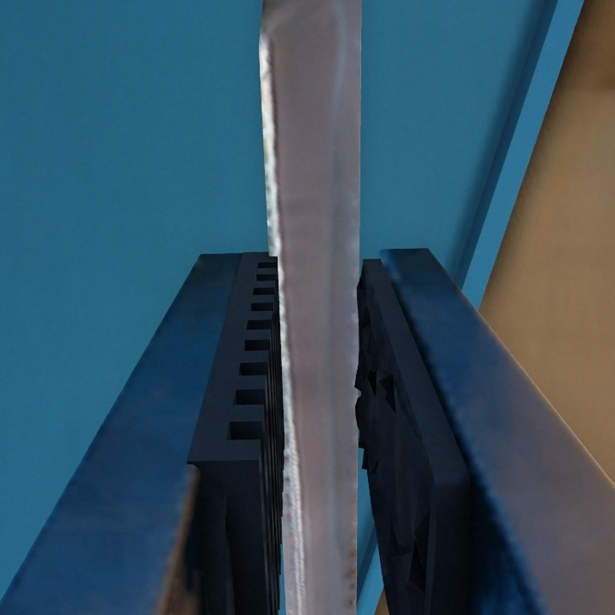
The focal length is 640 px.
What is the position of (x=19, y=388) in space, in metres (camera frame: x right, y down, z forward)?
(-0.050, 0.014, 0.111)

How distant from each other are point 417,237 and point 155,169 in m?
0.043

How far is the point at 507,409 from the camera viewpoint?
1.58 inches

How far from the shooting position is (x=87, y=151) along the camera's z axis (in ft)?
0.316

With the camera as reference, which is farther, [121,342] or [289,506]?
[121,342]

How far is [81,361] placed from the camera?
0.109m

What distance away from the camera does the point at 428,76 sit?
0.308 feet

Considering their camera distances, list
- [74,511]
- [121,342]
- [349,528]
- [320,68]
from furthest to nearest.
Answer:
[121,342] → [349,528] → [320,68] → [74,511]

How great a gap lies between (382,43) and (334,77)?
3.3 centimetres

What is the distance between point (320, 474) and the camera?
0.081 meters

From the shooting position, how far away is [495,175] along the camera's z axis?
9.7 centimetres

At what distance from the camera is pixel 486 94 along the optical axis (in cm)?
9.5

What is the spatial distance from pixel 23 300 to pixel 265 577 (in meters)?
0.082

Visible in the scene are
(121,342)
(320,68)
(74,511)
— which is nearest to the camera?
(74,511)

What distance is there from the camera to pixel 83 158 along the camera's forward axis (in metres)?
0.097

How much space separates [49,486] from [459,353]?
9.7 centimetres

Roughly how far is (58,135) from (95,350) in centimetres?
3.6

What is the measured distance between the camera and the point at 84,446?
0.115 meters

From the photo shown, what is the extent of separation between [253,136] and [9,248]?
4.3 centimetres

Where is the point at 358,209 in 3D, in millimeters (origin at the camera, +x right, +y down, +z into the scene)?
(6, -11, 69)

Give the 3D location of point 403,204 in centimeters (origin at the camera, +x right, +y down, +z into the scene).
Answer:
(1.5, -1.6, 10.1)

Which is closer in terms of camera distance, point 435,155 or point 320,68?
point 320,68
